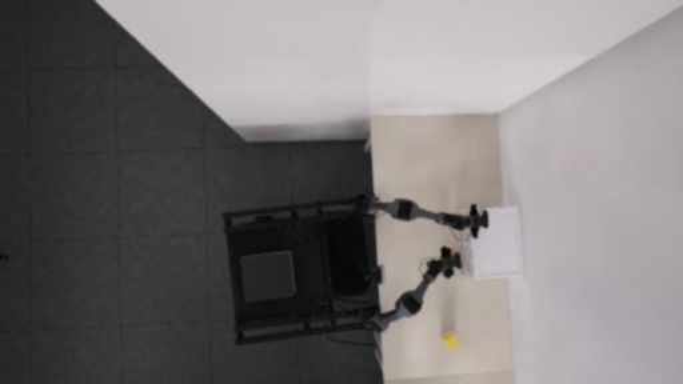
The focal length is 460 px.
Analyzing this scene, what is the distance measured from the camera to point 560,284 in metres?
1.91

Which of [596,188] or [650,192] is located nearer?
[650,192]

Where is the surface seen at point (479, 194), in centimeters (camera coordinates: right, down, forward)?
(75.8, 1.1, 251.8)

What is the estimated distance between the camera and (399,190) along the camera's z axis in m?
2.50

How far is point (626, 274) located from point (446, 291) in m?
1.09

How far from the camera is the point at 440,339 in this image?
97.10 inches

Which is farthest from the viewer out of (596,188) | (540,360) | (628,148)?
(540,360)

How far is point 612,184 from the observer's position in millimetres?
1540

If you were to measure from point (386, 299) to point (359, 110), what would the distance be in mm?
1015

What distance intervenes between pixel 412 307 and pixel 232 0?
1.49m

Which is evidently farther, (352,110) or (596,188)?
(352,110)

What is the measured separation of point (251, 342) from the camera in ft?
7.91

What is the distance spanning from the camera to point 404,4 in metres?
1.17

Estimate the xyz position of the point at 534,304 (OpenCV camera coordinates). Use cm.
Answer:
(91.2, 53.3, 217.1)

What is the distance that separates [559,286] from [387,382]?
104.8 cm

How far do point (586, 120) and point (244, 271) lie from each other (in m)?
1.71

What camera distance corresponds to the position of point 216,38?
1.36m

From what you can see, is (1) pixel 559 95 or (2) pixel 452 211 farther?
(2) pixel 452 211

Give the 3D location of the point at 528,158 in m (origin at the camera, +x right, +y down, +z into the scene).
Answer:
(0.881, -0.160, 2.158)

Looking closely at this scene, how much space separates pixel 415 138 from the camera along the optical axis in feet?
8.28

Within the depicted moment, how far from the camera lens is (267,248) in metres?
2.46

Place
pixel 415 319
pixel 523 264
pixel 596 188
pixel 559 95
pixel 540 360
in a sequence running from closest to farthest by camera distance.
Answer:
pixel 596 188 → pixel 559 95 → pixel 540 360 → pixel 523 264 → pixel 415 319

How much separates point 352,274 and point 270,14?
2.09 m
